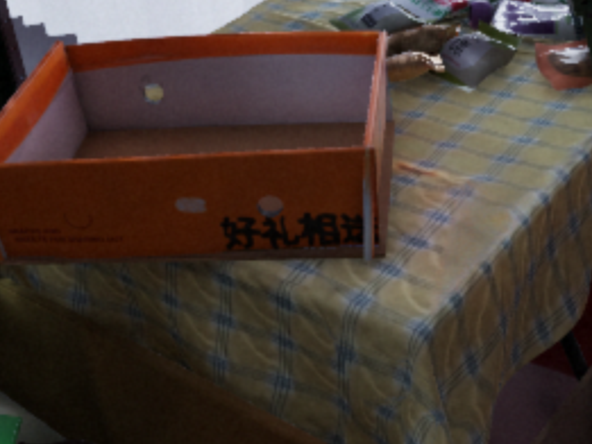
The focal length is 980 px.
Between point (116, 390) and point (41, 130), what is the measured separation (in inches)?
7.63

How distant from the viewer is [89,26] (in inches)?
97.01

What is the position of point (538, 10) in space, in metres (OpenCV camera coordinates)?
(0.221, -0.193, 0.872)

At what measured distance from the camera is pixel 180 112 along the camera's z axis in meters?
0.772

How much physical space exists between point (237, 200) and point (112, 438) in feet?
0.862

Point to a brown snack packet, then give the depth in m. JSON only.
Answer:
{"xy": [398, 71], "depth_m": 0.799}

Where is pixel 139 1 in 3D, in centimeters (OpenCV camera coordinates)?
(-36.3, -51.4, 227.8)

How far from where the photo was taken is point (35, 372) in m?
0.799

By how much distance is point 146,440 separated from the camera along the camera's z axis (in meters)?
0.732

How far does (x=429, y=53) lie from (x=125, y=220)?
35.1 centimetres

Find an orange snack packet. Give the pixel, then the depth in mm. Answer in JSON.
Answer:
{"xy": [559, 66], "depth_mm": 773}

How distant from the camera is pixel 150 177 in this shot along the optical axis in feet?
1.965

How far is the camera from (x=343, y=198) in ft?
1.953

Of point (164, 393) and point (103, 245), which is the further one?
point (164, 393)

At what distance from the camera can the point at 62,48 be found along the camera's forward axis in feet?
2.452

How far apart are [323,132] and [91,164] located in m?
0.209

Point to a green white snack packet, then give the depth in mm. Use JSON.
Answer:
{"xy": [481, 62], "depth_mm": 801}

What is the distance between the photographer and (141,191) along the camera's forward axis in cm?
60.5

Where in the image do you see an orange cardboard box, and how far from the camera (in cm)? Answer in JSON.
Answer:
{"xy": [318, 116], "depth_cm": 75.7}
